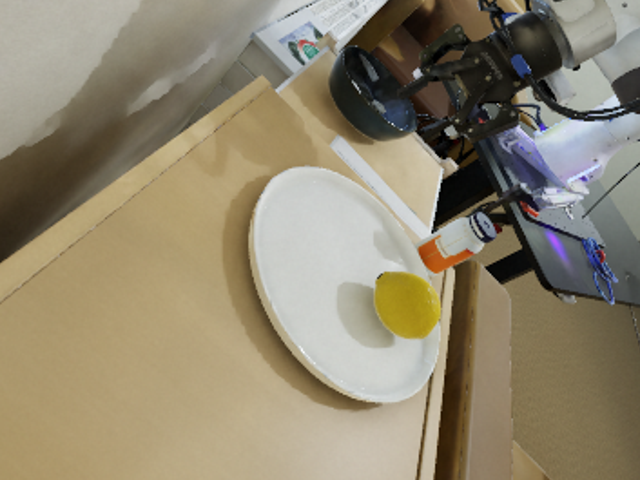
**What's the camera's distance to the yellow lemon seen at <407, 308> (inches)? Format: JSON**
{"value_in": 18.3}

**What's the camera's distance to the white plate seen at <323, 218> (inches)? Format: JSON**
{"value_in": 20.6}

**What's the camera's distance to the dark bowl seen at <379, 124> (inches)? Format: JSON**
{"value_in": 27.9}

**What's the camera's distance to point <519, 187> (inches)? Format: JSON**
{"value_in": 36.6}

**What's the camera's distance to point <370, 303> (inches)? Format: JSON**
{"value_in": 20.1}

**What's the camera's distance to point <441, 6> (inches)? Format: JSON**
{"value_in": 80.2}

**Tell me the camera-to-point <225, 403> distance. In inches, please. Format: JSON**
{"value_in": 14.0}

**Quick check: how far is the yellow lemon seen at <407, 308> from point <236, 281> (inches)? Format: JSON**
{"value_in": 6.8}

